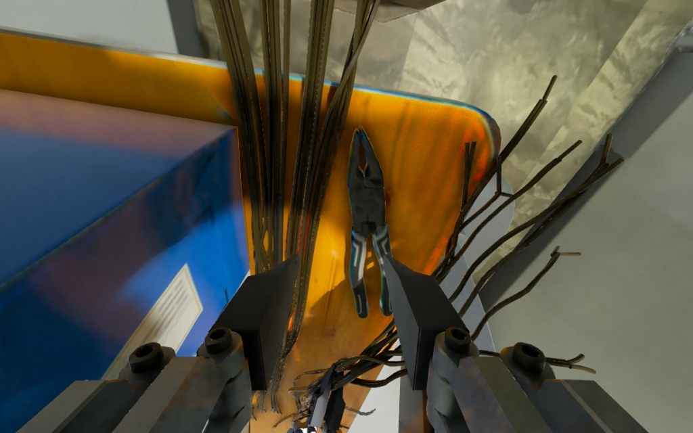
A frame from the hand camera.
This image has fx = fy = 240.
**How far back is point 259,147 relative to point 13,363, as seen by the camera? I need it in centimeters. Tell me briefly.**
It's 11.9 centimeters deeper.

**Need depth of point 30,292 from the camera. I need it in centimeters. Tell me briefly.**
I'd say 6.8 centimeters.

**Looking at this photo, what's the depth of point 135,276? I need it in centimeters. Tell me briefly.**
Depth: 11.3 centimeters.

**in the picture how much farther away point 46,188 is than point 1,432
I need it in centimeters. Tell me briefly.**
Close to 2.2 centimeters.

**Work out how far point 154,265 is from the camera's viewpoint. I need it in centimeters. Tell me briefly.**
Estimated at 12.6 centimeters.

